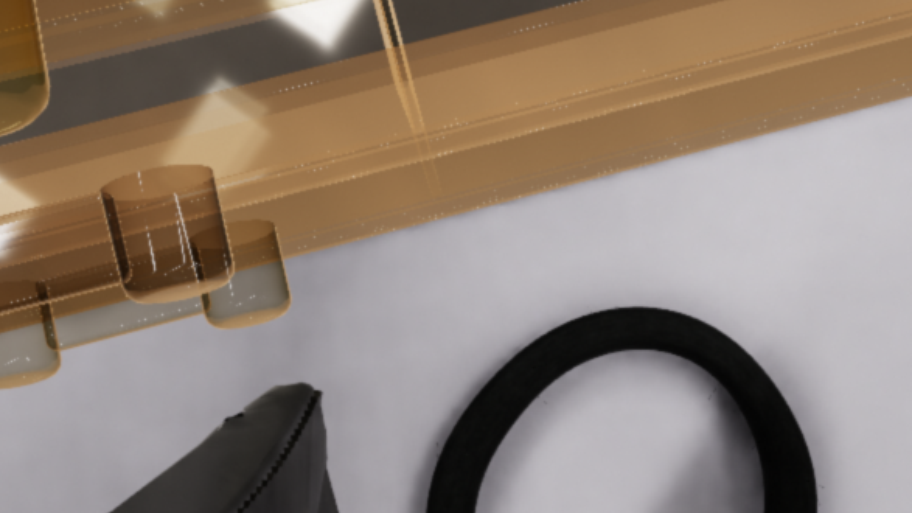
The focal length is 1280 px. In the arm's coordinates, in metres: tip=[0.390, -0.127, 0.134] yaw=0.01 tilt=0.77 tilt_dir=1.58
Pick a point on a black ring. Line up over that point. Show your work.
Black ring: pixel (726, 359)
Where the gripper would land: (639, 474)
Error right in the image ≈ 0.010 m
Error up in the image ≈ 0.013 m
Image right, in the arm's axes = (cos(yaw), sin(yaw)) = (cos(0.01), sin(0.01)) = (1.000, 0.010)
Image up, in the arm's axes = (-sin(yaw), cos(yaw)) = (-0.010, 1.000)
Move = error right * image right + error up * image up = 0.010 * (1.000, 0.010) + 0.013 * (-0.010, 1.000) = (0.010, 0.013) m
Target = tip + move = (0.390, -0.127) + (0.010, 0.013) = (0.400, -0.114) m
Length of the move = sqrt(0.010^2 + 0.013^2) = 0.016 m
Already lined up (within 0.02 m)? 0.016 < 0.02, so yes
